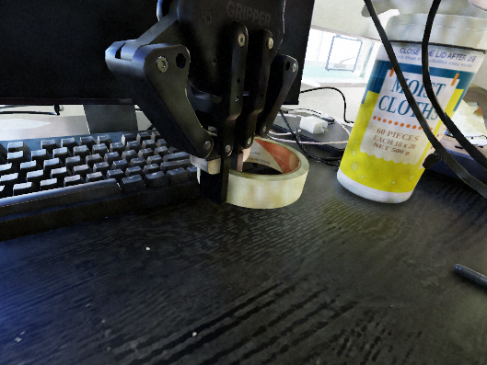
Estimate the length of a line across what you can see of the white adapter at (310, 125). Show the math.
Actual size ≈ 5.9 cm
Endpoints: (300, 125), (327, 125)
Size in the image = 327 - 300 = 27 px
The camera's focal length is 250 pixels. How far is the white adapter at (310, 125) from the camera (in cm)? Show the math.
Distance = focal length × actual size / size in the image = 250 × 5.9 / 27 = 54.6 cm
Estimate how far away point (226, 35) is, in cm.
11.8
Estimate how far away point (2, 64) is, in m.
0.22
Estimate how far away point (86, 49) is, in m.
0.24
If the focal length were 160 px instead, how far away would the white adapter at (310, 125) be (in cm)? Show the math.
Distance = focal length × actual size / size in the image = 160 × 5.9 / 27 = 35.0 cm
